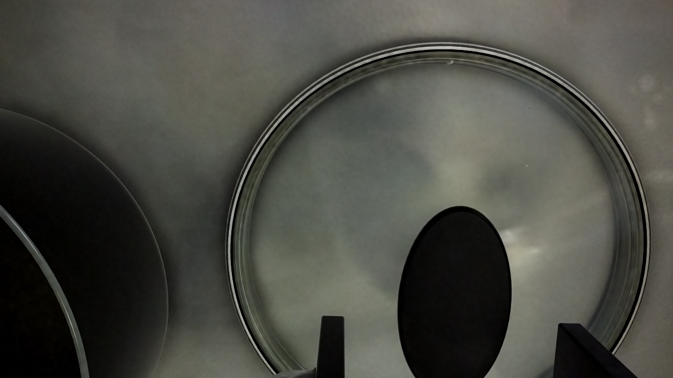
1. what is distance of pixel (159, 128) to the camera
Maybe 8.5 in.
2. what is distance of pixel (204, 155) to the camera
Maybe 8.5 in.
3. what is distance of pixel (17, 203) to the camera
Maybe 5.8 in.
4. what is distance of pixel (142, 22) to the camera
Maybe 8.1 in.
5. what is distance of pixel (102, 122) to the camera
Maybe 8.5 in.
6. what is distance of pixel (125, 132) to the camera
Maybe 8.5 in.
